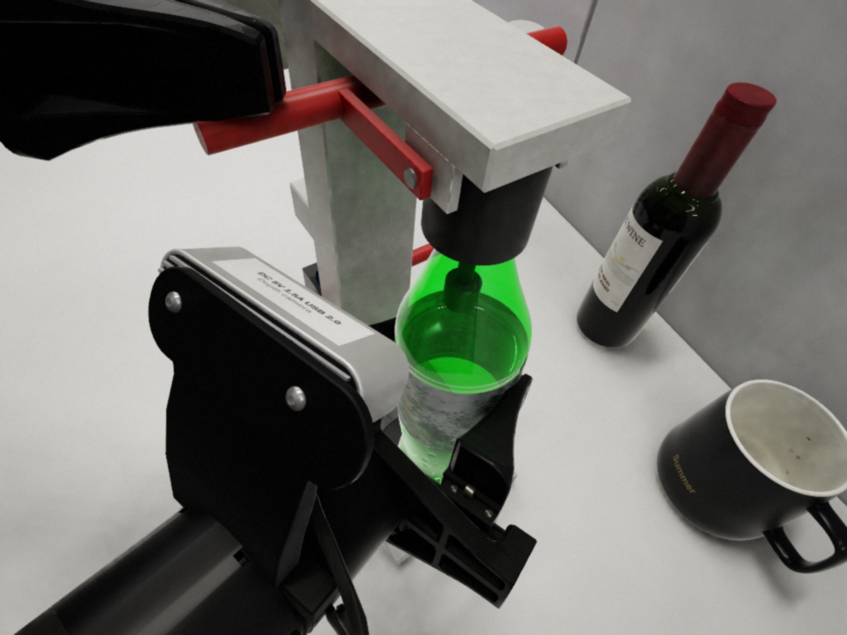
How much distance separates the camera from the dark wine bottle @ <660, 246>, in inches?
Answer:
Its depth is about 14.2 inches.
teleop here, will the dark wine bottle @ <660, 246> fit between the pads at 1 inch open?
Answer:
no
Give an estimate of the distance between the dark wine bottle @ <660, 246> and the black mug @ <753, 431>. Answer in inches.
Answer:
I get 6.8 inches.
